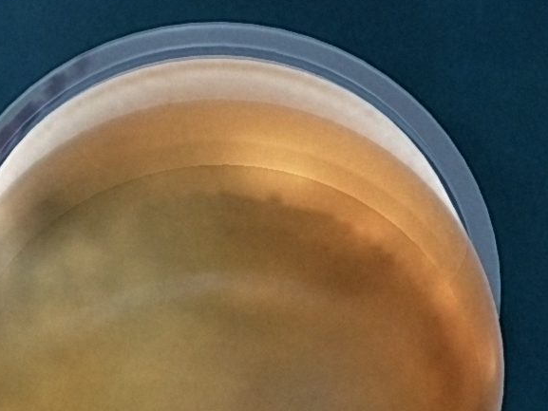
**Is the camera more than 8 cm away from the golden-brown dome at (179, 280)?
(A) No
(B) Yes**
(B)

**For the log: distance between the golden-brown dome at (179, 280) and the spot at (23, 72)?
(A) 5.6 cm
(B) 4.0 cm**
(A)

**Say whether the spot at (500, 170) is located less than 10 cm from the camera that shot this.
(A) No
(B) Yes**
(A)

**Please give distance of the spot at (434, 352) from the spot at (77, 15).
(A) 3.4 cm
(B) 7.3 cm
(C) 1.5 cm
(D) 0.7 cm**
(B)

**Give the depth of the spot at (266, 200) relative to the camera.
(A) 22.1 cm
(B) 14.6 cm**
(B)

